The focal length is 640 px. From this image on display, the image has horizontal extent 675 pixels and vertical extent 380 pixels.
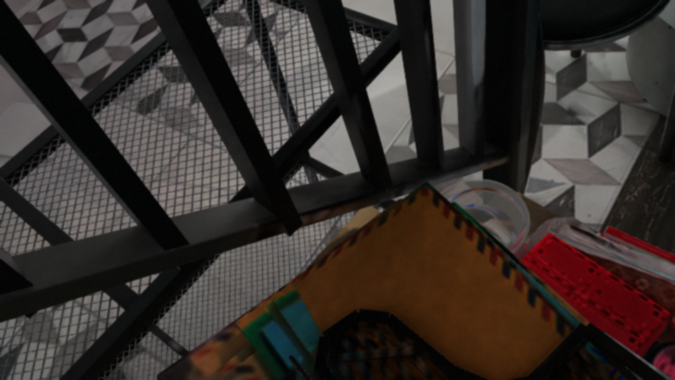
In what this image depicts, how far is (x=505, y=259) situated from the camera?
65.7 centimetres

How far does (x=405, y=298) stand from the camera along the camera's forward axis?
660 mm

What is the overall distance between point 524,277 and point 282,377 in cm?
26.3

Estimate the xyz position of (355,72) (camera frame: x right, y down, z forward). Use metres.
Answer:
(0.017, -0.112, 0.615)

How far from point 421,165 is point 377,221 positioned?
17.5cm

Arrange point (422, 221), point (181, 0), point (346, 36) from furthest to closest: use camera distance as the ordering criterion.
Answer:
point (422, 221) > point (346, 36) > point (181, 0)

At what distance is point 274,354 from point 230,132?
0.837 ft

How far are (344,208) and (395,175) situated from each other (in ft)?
0.395

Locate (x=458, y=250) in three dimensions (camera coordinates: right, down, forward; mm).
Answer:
(127, 63, 677)

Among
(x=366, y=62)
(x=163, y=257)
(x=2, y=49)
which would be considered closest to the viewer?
(x=2, y=49)

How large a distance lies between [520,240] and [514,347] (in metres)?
0.360

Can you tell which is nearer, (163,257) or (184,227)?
(163,257)

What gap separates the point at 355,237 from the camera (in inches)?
28.23

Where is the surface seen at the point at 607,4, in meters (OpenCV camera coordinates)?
(0.433, -0.297, 1.031)

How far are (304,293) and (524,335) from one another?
0.230 meters

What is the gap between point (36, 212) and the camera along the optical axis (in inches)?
29.46

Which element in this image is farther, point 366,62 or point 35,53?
point 366,62

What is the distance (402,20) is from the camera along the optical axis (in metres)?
0.682

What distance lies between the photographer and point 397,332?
61.9cm

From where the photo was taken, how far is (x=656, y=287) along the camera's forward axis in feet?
2.944

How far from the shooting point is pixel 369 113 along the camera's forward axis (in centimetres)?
66.6

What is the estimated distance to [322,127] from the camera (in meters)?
0.731

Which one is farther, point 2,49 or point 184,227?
point 184,227
